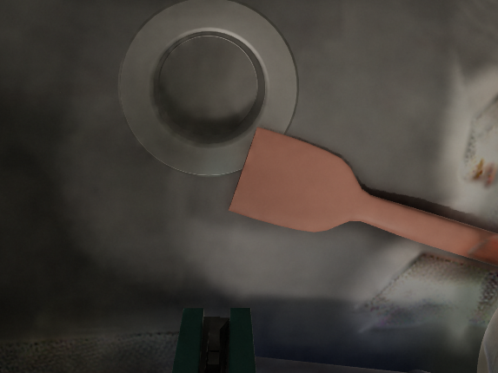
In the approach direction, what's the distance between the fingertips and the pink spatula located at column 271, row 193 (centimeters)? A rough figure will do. 15 centimeters
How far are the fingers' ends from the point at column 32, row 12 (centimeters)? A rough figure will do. 20 centimeters
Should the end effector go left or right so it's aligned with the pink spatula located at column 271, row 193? Right
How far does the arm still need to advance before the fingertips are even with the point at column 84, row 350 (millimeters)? 112 millimeters
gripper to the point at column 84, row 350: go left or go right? Left
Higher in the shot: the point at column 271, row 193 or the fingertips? The point at column 271, row 193
